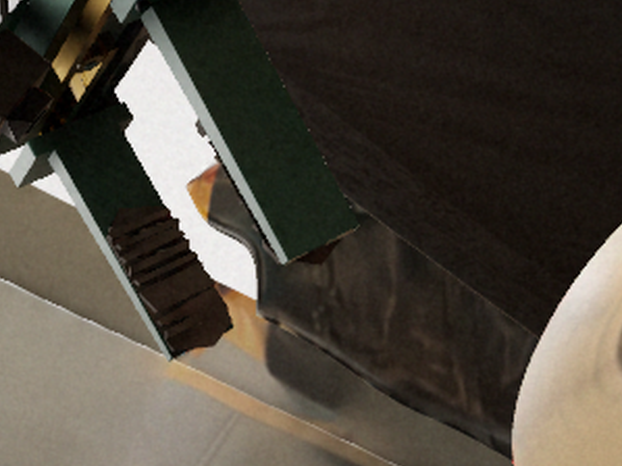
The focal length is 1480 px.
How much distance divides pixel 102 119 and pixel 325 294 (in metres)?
0.535

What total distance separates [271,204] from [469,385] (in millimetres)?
609

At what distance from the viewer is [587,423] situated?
29.1 cm

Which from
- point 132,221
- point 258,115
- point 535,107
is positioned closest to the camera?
point 258,115

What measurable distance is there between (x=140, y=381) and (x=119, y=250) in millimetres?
686

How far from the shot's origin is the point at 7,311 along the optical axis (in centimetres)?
113.0

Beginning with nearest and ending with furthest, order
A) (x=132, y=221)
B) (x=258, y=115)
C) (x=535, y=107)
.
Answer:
(x=258, y=115)
(x=132, y=221)
(x=535, y=107)

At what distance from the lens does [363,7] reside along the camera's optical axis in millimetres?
713

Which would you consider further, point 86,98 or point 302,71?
point 302,71

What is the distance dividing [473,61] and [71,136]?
0.294m

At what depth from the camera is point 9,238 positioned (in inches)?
46.66

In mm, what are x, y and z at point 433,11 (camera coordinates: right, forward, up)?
(57, 700, 103)

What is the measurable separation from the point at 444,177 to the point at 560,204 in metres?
0.062

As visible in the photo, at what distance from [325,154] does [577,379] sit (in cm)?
50.5

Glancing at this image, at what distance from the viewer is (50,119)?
18.80 inches

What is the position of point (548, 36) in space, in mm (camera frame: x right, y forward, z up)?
(108, 687, 90)

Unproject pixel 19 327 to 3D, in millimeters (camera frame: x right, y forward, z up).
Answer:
(-223, 1124, -72)

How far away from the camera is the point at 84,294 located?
118.0 centimetres

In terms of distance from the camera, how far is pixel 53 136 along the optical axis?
1.529 feet

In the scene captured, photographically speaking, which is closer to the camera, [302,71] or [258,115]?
[258,115]

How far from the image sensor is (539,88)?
71.3cm

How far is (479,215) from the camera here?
795 mm
